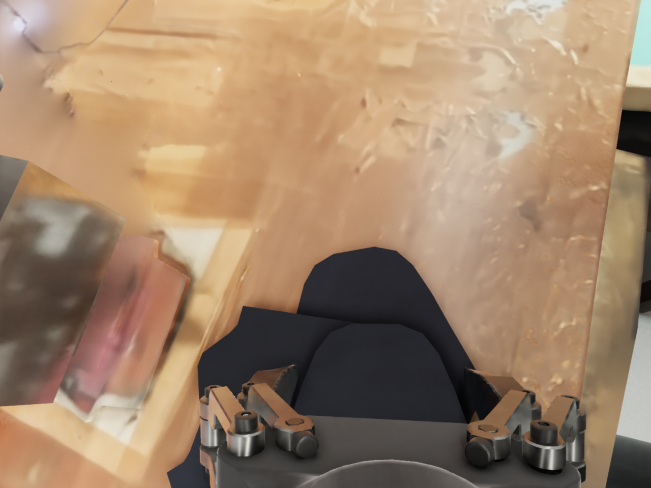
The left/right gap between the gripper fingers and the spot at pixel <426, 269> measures 2.7 cm to the right.
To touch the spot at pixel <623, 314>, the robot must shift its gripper 17.2 cm to the right, 1.3 cm up and 9.9 cm forward.
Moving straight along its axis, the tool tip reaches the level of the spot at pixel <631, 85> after 25.4 cm.
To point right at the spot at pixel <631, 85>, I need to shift 25.9 cm to the right and 22.0 cm up.
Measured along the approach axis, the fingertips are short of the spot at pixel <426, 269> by 2.7 cm.
